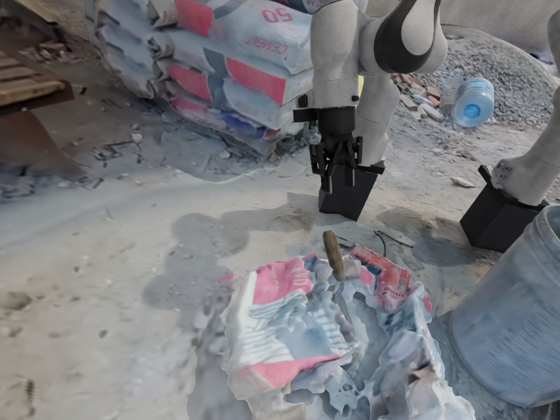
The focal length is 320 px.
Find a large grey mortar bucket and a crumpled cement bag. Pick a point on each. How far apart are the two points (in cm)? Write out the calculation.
Large grey mortar bucket: pixel (539, 296), depth ≈ 60.8 cm
Crumpled cement bag: pixel (297, 352), depth ≈ 57.0 cm
Gap across the image ≈ 46.5 cm
Depth gap = 60.8 - 57.0 = 3.8 cm
Straight-line distance = √(gap across the image² + depth gap²) = √(46.5² + 3.8²) = 46.7 cm
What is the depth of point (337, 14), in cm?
55.0
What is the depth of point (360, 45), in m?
0.590
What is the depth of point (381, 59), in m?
0.546
